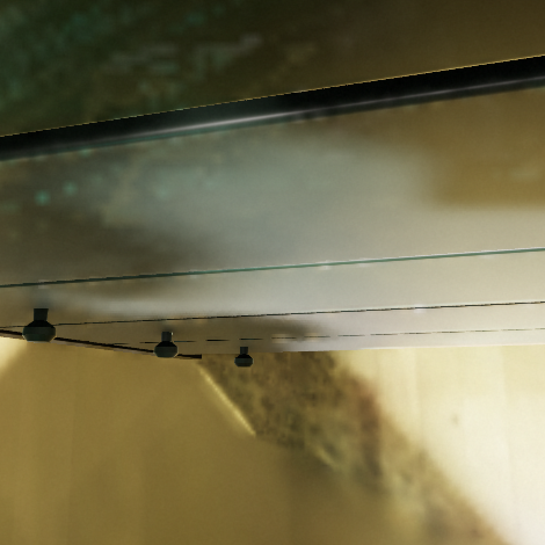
What's the depth to the point at (426, 17)?
around 5.6 in

What's the depth to the point at (424, 406)?
around 43.3 in

What's the depth to the point at (145, 133)?
around 8.5 in

What's the depth to the point at (52, 115)?
around 7.6 in

What's the depth to the point at (302, 474)?
around 45.1 in

What's the depth to the point at (356, 202)?
around 11.2 in

Tell me how far it is between the point at (426, 17) and the point at (52, 115).
around 4.0 in

Could you work out the distance between the point at (356, 202) and the point at (145, 133)?
around 3.9 in

